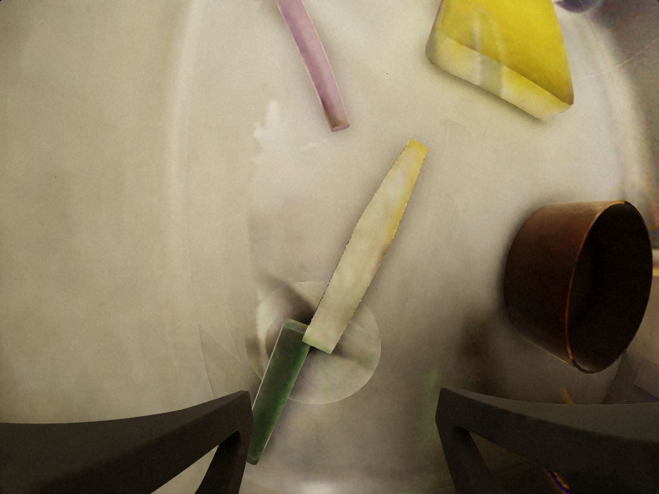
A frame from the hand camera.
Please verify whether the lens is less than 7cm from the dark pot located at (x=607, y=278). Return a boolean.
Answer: false
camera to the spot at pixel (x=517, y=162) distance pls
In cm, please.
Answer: 11.9cm
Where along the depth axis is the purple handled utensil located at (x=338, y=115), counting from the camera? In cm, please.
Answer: 11.3cm
